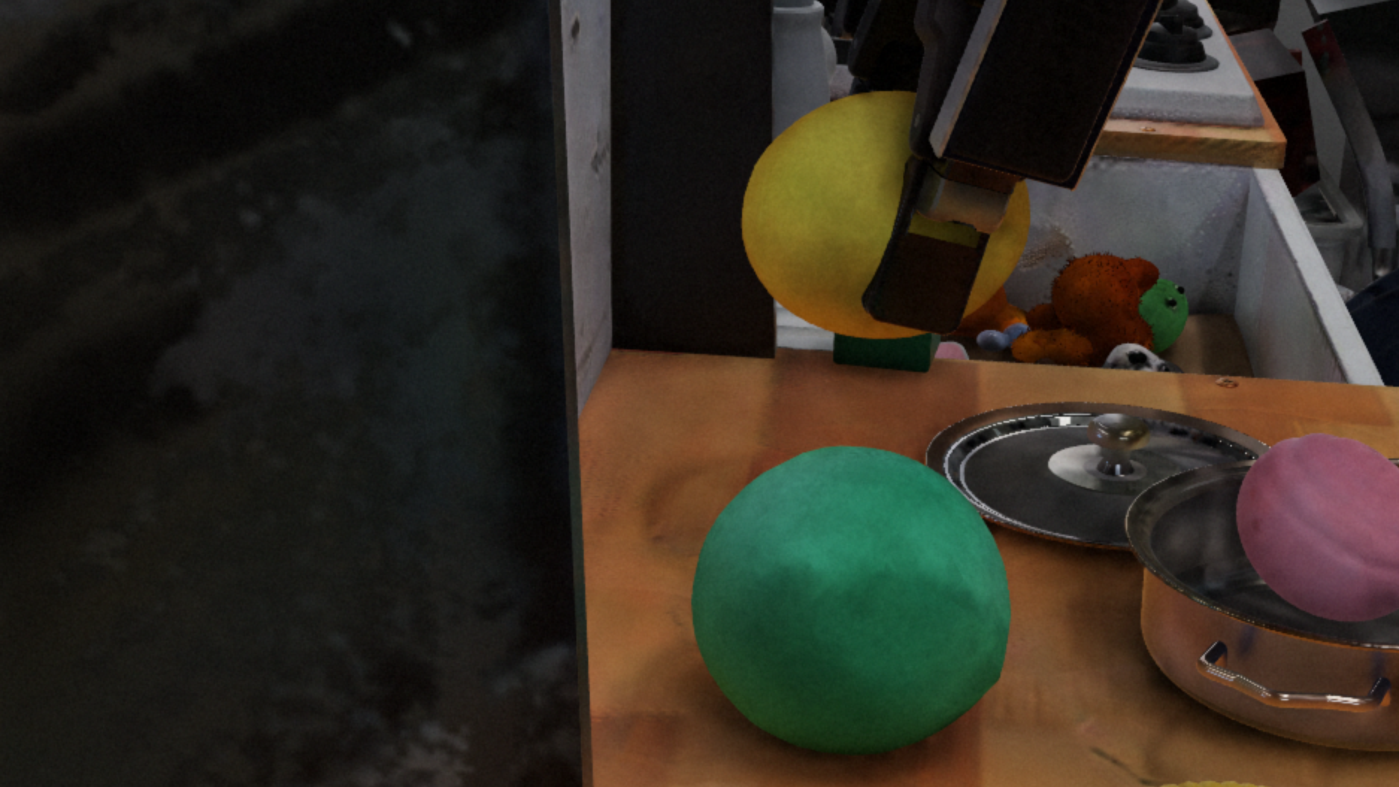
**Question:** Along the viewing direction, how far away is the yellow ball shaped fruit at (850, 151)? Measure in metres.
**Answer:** 0.49

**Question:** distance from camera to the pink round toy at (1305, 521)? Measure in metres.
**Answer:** 0.47

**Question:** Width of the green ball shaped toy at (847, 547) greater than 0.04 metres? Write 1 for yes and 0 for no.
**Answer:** 1

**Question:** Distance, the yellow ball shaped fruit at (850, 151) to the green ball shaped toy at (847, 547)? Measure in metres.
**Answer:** 0.11

